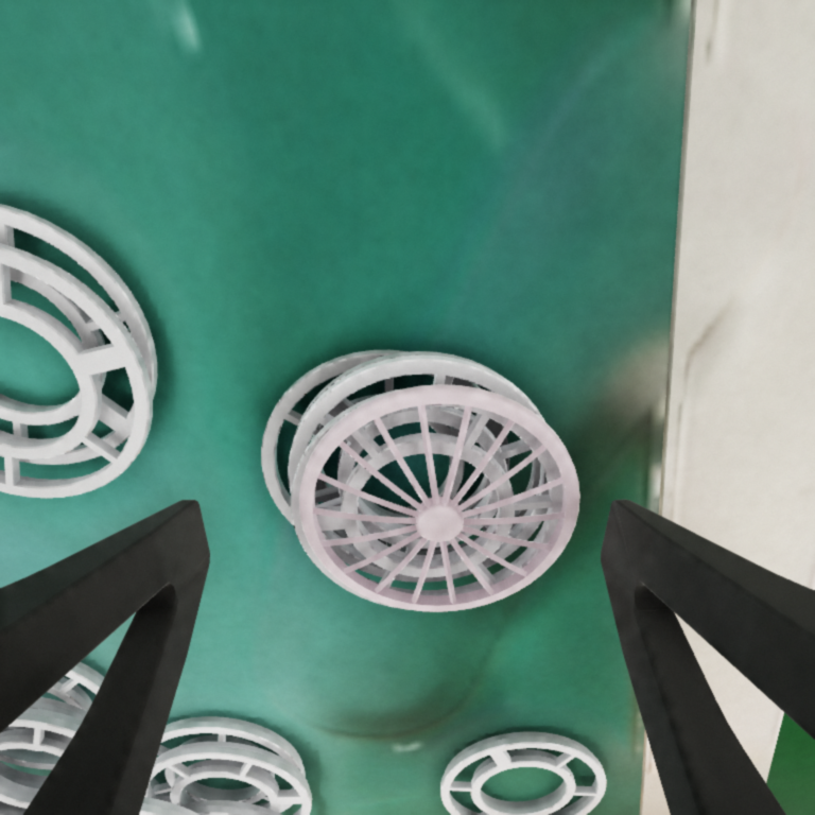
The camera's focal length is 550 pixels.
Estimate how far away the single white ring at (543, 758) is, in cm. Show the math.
Physical size ≈ 4.9 cm
Opposite edges: (444, 773), (604, 773)
Size in the image = 604 − 444 = 160 px
Depth = focal length × physical size ÷ size in the image = 550 × 4.9 ÷ 160 = 16.8 cm
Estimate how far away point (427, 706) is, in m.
0.163
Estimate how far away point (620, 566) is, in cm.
9.4
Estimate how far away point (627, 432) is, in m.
0.119
